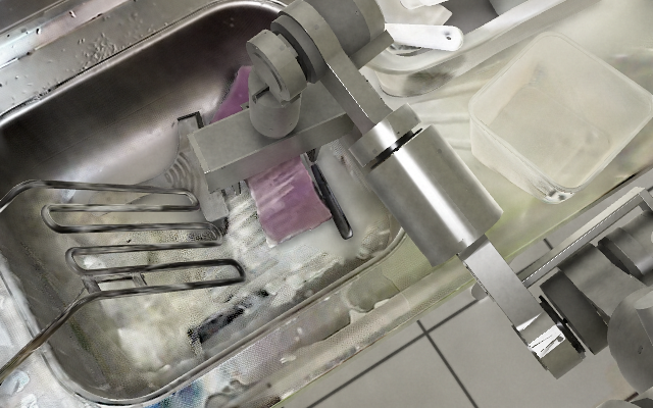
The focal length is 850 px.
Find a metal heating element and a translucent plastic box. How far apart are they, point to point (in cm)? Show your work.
Metal heating element: at (139, 281), depth ≈ 81.4 cm
Translucent plastic box: at (575, 135), depth ≈ 88.6 cm
Gap in the image plane ≈ 46.4 cm
Depth gap = 88.6 − 81.4 = 7.2 cm
Distance = √(gap in the image plane² + depth gap²) = √(46.4² + 7.2²) = 47.0 cm
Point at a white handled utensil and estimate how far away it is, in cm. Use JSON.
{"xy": [419, 33], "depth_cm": 81.4}
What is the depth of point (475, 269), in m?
0.666
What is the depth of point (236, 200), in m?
1.015
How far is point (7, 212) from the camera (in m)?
0.966
